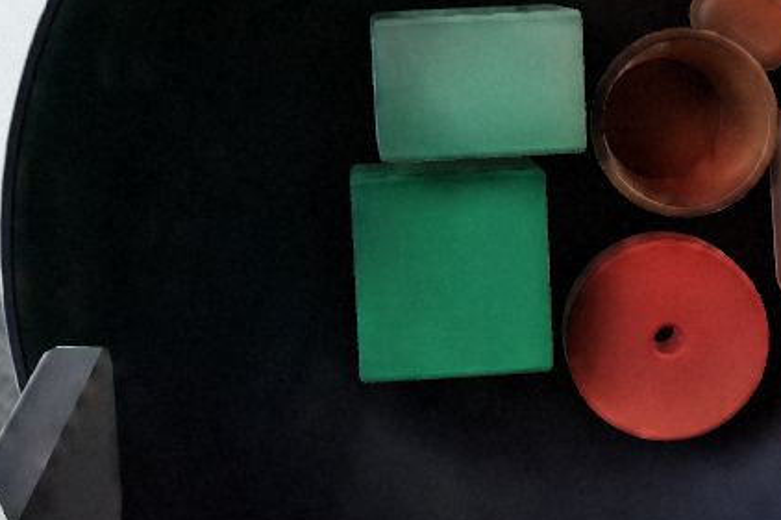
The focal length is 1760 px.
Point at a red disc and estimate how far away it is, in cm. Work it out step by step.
Position in the image: (719, 300)
Edges: (590, 261), (739, 410)
Apparent size = √((739 - 590)² + (410 - 261)²) = 211 px
Real size ≈ 3.6 cm
Distance = focal length · real size / apparent size = 1760 · 3.6 / 211 = 30.0 cm
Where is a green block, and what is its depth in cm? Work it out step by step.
Position in the image: (421, 269)
Edges: (355, 273), (549, 264)
Apparent size = √((549 - 355)² + (273 - 264)²) = 194 px
Real size ≈ 3.1 cm
Distance = focal length · real size / apparent size = 1760 · 3.1 / 194 = 28.1 cm
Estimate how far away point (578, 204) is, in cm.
30.7
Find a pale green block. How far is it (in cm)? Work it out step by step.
Position in the image: (526, 56)
Edges: (374, 87), (584, 77)
Apparent size = √((584 - 374)² + (87 - 77)²) = 210 px
Real size ≈ 3.3 cm
Distance = focal length · real size / apparent size = 1760 · 3.3 / 210 = 27.7 cm
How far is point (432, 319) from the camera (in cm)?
28.2
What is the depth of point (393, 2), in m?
0.302
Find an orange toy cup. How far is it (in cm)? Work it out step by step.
Position in the image: (680, 123)
Edges: (632, 44), (776, 141)
Apparent size = √((776 - 632)² + (141 - 44)²) = 174 px
Real size ≈ 2.8 cm
Distance = focal length · real size / apparent size = 1760 · 2.8 / 174 = 28.3 cm
